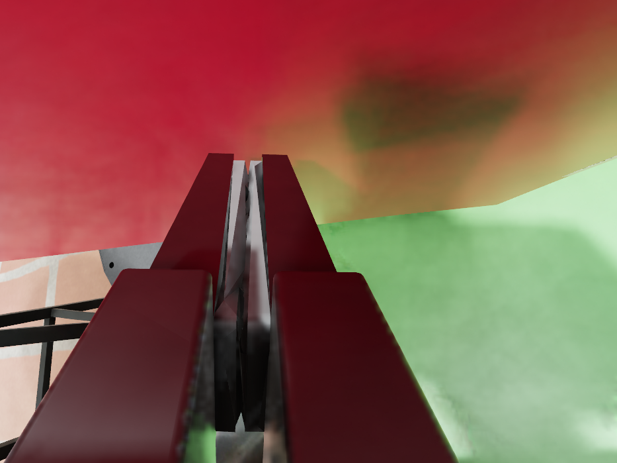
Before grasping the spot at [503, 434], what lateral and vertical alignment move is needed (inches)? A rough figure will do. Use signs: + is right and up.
5, -6
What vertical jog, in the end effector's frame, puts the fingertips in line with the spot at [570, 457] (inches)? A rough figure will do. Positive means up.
-6
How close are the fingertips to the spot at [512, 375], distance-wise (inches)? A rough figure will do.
8
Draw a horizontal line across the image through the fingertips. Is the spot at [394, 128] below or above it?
above
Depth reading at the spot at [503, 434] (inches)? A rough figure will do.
8
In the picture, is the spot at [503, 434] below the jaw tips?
yes
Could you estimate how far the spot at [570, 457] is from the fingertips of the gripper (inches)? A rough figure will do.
9
